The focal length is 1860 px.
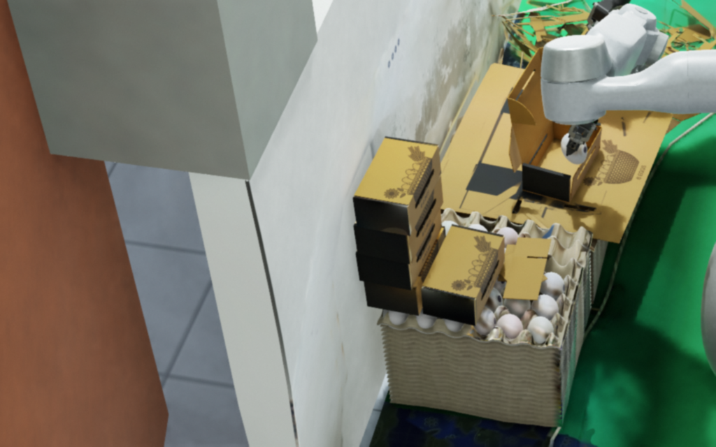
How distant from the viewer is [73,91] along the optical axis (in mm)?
2408

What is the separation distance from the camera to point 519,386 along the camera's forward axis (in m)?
3.06

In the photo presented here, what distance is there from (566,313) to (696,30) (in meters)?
1.03

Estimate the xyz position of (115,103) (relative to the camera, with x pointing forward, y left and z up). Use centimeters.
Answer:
(240.0, 31.3, 15.6)

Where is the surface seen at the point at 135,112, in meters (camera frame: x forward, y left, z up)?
(2.402, 0.287, 0.143)

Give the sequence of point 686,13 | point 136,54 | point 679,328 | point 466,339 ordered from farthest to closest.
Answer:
1. point 686,13
2. point 679,328
3. point 466,339
4. point 136,54

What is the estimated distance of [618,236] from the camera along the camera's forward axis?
3.19 meters

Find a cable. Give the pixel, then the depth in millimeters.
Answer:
[615,265], 3361 millimeters

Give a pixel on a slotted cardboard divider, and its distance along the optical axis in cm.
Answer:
(533, 269), 304.2 cm

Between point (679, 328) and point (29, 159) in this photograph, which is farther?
point (679, 328)

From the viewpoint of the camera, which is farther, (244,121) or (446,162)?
(446,162)

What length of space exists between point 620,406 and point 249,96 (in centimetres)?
105.6

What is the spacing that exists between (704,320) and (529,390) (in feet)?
1.01

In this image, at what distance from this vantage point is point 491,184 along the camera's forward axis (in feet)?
10.86

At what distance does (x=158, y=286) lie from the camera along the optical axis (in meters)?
3.45

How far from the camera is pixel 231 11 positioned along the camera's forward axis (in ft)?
7.47

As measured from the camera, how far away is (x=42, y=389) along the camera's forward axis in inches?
95.19

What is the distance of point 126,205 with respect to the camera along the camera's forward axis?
3.62 meters

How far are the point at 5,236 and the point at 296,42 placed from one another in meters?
0.51
